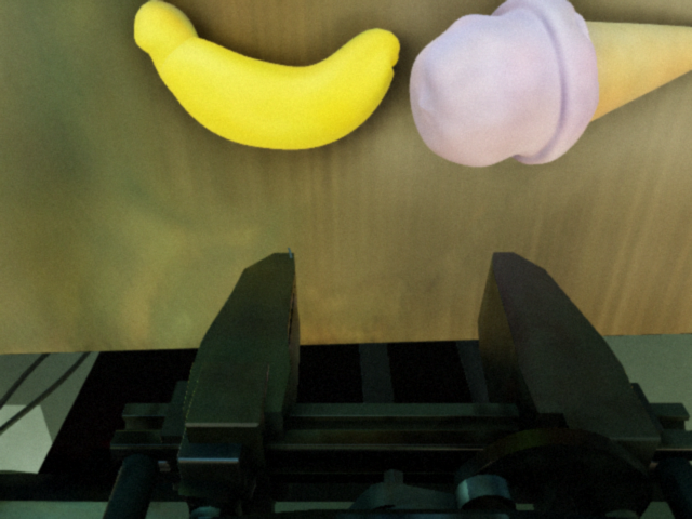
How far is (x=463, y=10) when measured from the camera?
0.160 m

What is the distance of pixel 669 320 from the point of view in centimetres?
22.2

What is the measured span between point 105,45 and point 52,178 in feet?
0.152

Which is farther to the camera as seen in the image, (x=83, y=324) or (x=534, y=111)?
(x=83, y=324)

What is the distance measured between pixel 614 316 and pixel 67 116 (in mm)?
196

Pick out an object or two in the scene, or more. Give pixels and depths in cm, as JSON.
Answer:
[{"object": "yellow banana", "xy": [283, 121], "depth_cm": 15.3}]

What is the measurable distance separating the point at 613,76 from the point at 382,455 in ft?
0.348

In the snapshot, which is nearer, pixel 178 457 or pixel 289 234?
pixel 178 457

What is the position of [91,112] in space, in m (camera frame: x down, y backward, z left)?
(-0.042, -0.171, 0.073)

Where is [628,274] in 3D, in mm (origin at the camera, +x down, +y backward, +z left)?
(5, -209, -100)

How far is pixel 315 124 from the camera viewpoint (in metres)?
0.154

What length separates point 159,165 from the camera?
181mm

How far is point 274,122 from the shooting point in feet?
0.501

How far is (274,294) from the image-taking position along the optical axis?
118mm

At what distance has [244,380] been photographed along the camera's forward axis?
0.097 meters

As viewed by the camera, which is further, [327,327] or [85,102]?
[327,327]

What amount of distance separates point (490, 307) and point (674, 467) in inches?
1.77

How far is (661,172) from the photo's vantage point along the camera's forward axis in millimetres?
188
